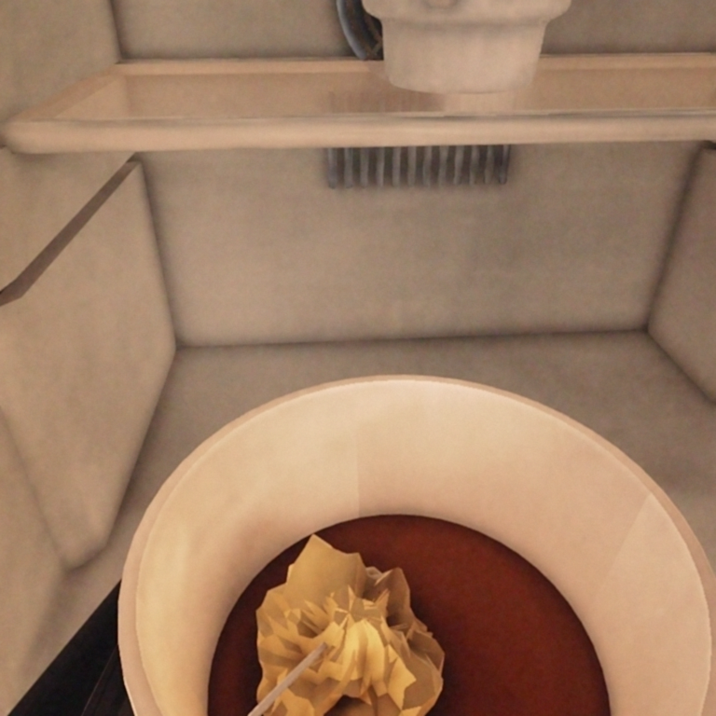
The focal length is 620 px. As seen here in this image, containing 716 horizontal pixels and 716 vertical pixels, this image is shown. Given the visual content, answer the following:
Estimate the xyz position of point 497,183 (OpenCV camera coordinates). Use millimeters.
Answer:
(73, -91, 323)

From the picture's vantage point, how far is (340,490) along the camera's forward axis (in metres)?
0.121

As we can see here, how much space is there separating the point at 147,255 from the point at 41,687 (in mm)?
265

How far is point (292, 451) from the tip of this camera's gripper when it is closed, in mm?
28

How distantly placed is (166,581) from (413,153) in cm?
26.4

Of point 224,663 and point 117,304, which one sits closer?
point 224,663

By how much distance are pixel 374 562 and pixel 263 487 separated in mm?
26

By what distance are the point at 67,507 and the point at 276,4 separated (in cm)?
22.6

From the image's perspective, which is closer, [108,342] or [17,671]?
[17,671]

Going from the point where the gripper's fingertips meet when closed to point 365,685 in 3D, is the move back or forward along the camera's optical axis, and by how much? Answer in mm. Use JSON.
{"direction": "back", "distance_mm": 21}

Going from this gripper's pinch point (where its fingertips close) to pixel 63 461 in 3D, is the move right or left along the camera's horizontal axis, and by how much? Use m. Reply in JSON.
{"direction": "left", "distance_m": 0.109}

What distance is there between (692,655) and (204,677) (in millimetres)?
69

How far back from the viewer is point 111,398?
0.832ft

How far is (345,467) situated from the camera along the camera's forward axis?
0.119 metres

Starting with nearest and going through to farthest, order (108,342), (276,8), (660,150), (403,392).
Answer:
(403,392) < (108,342) < (276,8) < (660,150)

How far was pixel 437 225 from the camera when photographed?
334 mm

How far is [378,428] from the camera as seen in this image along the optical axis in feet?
0.381

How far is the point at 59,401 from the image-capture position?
0.673 ft

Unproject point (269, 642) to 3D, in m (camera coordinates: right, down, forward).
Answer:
(-0.013, 0.040, 0.088)

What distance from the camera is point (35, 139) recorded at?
177 mm

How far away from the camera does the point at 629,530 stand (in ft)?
0.307

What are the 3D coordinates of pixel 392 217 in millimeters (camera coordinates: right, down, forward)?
(18, -75, 330)

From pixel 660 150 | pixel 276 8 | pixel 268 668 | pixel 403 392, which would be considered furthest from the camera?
pixel 660 150

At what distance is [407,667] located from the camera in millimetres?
81

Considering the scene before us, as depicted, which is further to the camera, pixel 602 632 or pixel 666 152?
pixel 666 152

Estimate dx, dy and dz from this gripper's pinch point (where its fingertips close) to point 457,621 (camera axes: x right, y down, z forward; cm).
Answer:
(1.0, 1.1, 0.4)

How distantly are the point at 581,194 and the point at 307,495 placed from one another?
273 millimetres
